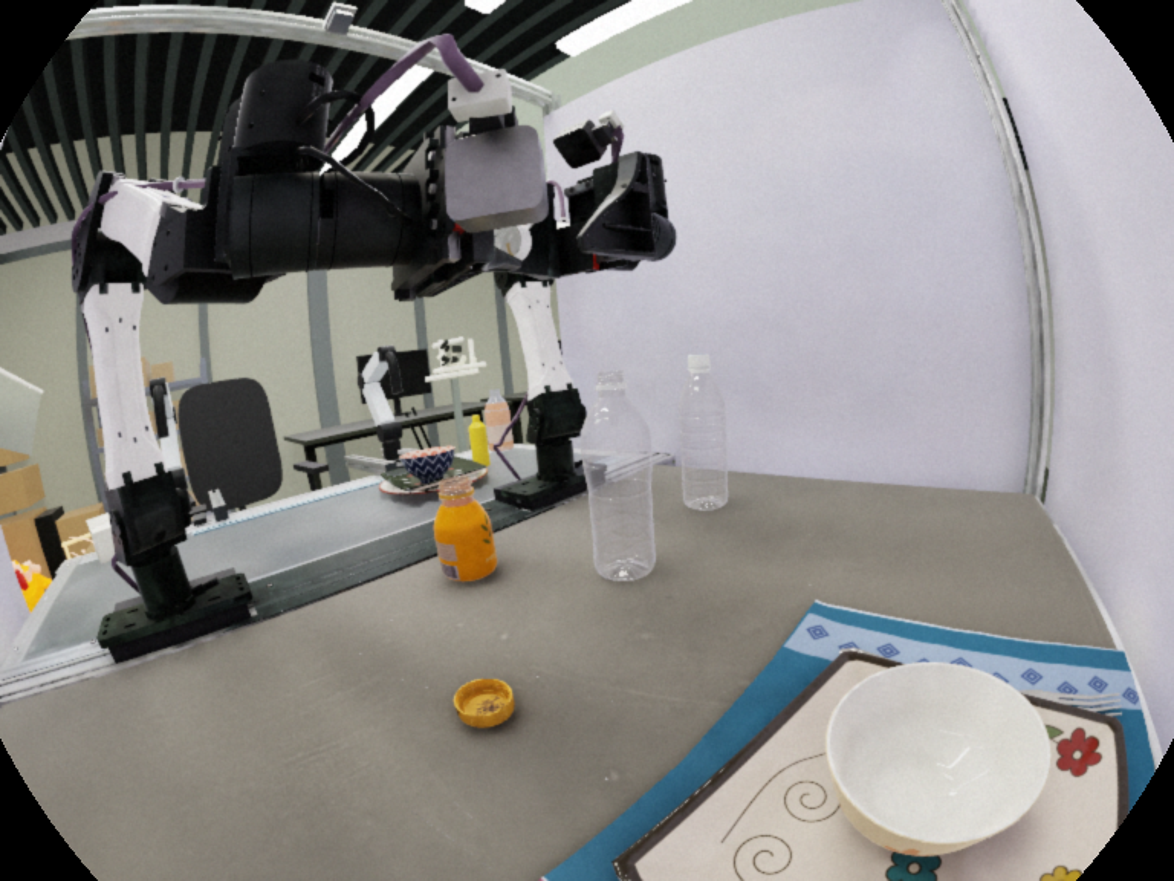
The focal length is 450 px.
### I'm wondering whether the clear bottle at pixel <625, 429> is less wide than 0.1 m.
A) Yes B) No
A

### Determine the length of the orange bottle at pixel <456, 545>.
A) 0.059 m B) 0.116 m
B

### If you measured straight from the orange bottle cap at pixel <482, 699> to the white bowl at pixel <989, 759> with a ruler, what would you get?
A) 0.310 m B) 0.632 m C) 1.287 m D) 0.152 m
A

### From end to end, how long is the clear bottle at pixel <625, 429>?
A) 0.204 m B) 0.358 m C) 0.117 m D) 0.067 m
A

